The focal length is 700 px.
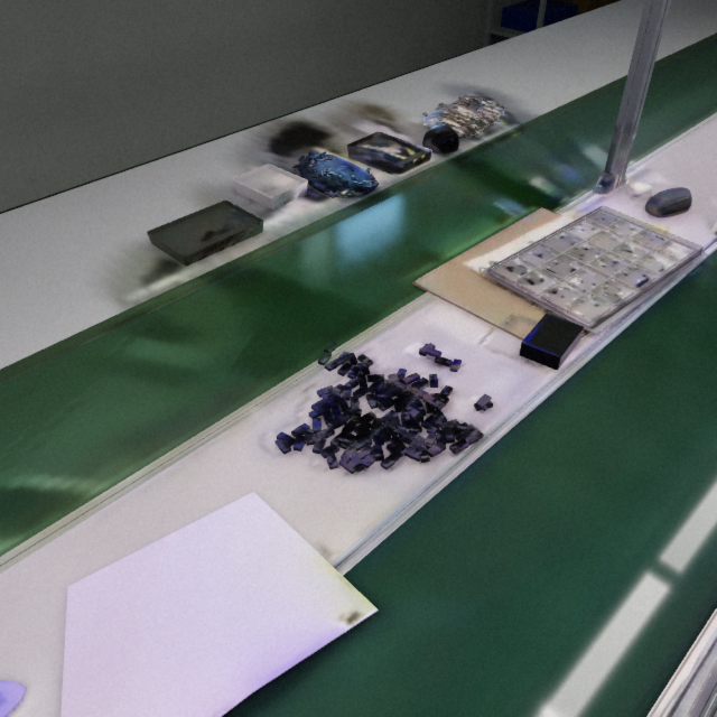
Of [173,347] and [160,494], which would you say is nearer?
[160,494]

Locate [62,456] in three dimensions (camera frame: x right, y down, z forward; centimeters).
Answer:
(-51.1, 16.9, 120.5)

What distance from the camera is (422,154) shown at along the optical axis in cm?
210.9

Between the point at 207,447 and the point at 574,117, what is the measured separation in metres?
1.870

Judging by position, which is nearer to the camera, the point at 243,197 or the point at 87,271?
the point at 87,271

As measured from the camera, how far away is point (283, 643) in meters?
0.936

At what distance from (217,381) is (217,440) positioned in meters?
0.164

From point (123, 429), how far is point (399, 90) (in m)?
1.875

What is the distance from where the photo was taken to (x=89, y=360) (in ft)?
4.610

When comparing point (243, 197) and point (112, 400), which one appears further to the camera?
point (243, 197)

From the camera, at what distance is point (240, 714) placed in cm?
87.2

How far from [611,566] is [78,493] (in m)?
0.844

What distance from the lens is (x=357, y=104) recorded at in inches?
98.80

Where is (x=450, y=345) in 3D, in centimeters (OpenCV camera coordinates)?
(19.0, -2.7, 143.7)

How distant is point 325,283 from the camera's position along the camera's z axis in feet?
5.315

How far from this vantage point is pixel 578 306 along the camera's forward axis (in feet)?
4.959

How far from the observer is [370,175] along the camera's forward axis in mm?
2021
